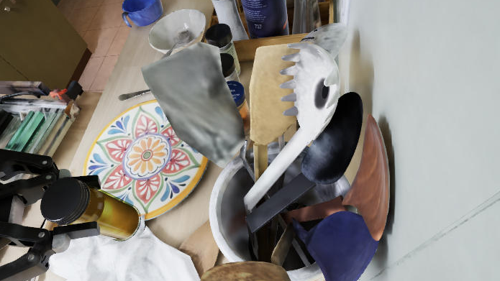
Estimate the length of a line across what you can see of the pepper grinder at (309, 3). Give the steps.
Actual size: about 4.6 cm
Edge pixels: (294, 3), (318, 3)
Apparent size = 318 - 294 = 24 px
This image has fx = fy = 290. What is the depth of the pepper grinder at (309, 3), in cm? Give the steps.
Distance from the camera = focal length * actual size / apparent size = 290 * 4.6 / 24 = 55.6 cm
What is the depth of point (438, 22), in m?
0.096
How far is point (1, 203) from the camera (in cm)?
27.1
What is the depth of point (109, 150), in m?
0.604
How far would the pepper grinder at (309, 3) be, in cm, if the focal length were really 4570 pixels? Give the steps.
Distance from the camera = focal length * actual size / apparent size = 4570 * 4.6 / 24 = 875.9 cm
